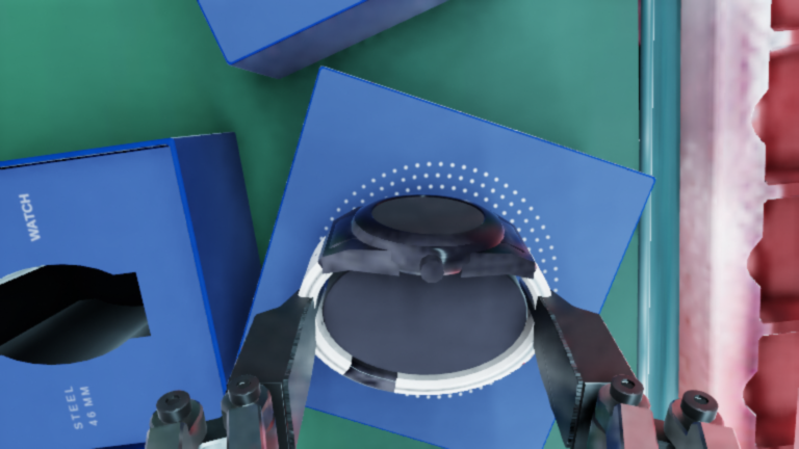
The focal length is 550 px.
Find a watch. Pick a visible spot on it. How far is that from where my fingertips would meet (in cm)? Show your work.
Where the fingertips would meet: at (421, 277), depth ≈ 17.7 cm
Watch: at (452, 295), depth ≈ 15.3 cm
Forward = object depth - fingertip depth = 15.3 - 17.7 = -2.4 cm
Right of the fingertips ≈ 0.7 cm
Down from the fingertips ≈ 0.3 cm
Total distance = sqrt(forward^2 + right^2 + down^2) = sqrt((-2.4)^2 + 0.7^2 + 0.3^2) = 2.5 cm
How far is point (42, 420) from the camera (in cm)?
22.0
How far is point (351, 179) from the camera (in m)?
0.20
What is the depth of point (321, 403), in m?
0.21
